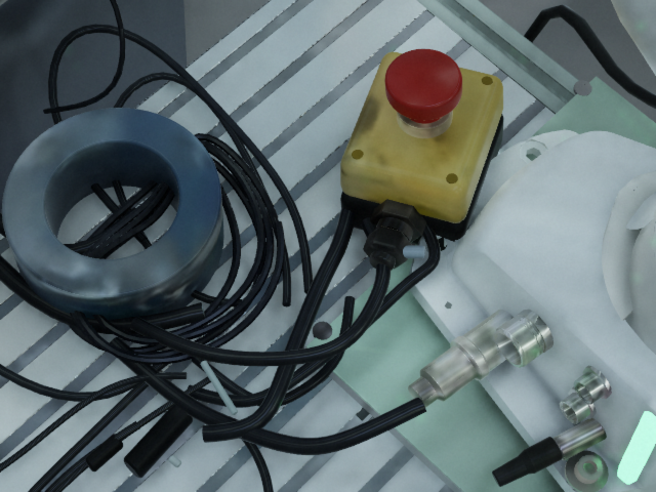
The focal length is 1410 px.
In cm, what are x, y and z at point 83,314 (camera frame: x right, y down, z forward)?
(-12.9, 3.6, 74.3)

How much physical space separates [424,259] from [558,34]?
3.468 ft

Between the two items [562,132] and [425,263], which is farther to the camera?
[562,132]

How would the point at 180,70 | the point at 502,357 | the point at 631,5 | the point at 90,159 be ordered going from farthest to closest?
the point at 180,70 > the point at 90,159 > the point at 502,357 > the point at 631,5

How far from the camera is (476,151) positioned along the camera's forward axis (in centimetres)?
74.1

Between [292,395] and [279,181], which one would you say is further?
[279,181]

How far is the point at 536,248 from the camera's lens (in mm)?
684

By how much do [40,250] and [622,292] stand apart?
0.298 m

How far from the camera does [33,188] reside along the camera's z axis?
2.442 ft

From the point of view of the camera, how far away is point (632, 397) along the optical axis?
653 mm

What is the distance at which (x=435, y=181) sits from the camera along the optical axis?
2.399ft

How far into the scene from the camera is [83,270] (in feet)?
2.385

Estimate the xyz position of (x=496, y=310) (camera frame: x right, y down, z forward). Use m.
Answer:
(0.087, 0.033, 0.730)

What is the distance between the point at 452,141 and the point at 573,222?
0.095m

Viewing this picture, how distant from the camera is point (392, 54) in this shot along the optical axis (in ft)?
2.550

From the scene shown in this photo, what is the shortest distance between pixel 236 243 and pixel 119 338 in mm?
82

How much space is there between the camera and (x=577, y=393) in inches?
26.64

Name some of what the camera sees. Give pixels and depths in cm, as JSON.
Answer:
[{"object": "emergency stop button", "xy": [399, 146], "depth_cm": 74.5}, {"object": "loose cable", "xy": [119, 70], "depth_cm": 73.5}]
